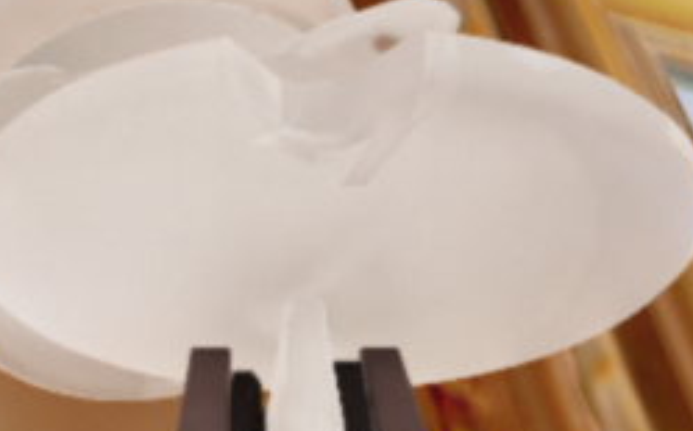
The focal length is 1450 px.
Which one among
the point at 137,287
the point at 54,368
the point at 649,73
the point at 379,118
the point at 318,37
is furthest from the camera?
the point at 649,73

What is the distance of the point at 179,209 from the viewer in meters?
0.128

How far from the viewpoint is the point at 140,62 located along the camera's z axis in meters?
0.119

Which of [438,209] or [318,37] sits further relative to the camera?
[318,37]

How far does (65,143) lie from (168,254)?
0.055 ft

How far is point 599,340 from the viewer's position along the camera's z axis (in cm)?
20.7

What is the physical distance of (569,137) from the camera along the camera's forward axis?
0.409ft

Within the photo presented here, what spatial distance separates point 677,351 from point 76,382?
0.321 feet

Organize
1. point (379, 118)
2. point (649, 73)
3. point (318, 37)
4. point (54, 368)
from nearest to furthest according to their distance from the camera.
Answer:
point (379, 118) < point (318, 37) < point (54, 368) < point (649, 73)

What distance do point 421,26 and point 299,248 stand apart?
0.248 ft

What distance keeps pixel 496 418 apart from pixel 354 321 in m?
0.106

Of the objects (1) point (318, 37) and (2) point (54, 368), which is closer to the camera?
(1) point (318, 37)

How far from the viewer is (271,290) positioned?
0.456 ft

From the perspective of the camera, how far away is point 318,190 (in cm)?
12.6

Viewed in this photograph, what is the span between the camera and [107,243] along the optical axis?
0.134 metres

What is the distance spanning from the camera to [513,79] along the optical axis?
119 mm

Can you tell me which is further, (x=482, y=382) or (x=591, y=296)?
(x=482, y=382)

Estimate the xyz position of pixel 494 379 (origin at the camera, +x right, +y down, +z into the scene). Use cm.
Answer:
(2.5, 2.8, 25.1)

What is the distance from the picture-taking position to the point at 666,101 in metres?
0.262

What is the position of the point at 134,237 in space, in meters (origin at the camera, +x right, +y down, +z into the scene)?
(-0.019, 0.002, 0.133)

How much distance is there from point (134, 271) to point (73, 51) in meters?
0.159

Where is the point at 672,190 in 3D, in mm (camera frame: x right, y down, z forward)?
(30, -2, 135)
